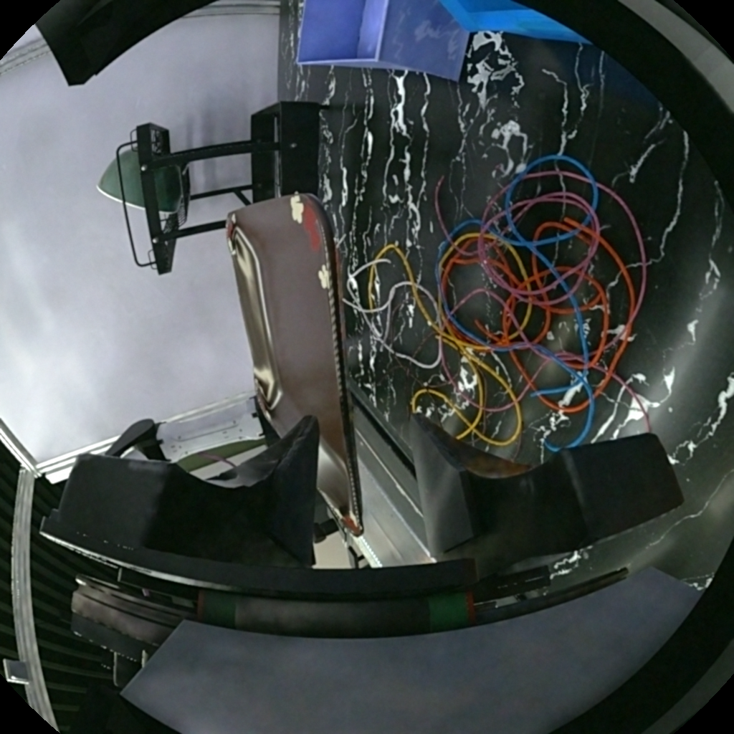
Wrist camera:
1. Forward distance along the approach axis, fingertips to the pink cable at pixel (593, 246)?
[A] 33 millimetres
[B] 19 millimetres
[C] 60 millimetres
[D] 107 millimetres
[C] 60 millimetres
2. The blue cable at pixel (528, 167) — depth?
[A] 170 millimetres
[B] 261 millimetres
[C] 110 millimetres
[A] 170 millimetres
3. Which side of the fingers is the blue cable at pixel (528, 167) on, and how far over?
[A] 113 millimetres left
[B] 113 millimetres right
[B] 113 millimetres right
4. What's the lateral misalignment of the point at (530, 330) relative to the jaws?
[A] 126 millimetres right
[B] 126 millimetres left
[A] 126 millimetres right
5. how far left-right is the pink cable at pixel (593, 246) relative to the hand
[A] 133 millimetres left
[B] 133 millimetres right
[B] 133 millimetres right
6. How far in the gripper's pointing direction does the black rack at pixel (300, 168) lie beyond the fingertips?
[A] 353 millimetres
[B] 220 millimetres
[A] 353 millimetres
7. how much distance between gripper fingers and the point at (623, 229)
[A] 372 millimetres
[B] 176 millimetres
[B] 176 millimetres
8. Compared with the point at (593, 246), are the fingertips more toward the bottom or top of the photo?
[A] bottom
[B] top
[A] bottom
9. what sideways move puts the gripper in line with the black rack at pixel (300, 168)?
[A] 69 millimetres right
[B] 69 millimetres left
[B] 69 millimetres left
